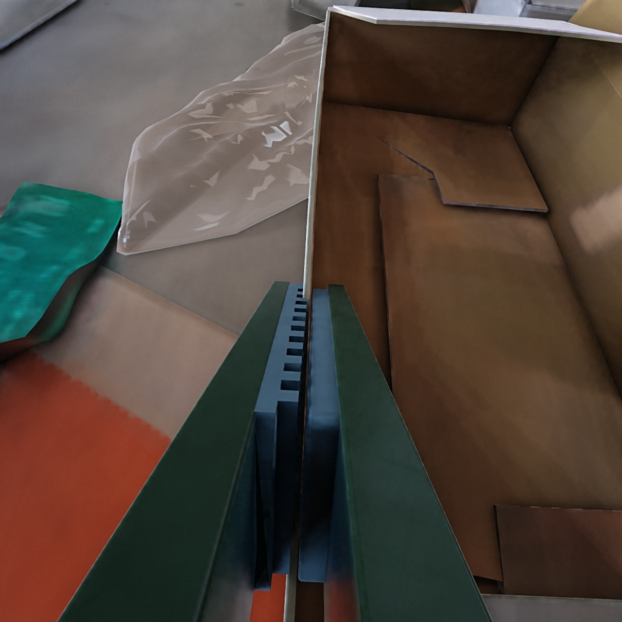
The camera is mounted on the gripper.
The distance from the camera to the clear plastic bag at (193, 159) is 154 millimeters.
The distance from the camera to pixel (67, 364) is 124 millimeters.
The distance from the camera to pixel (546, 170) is 141 millimeters.
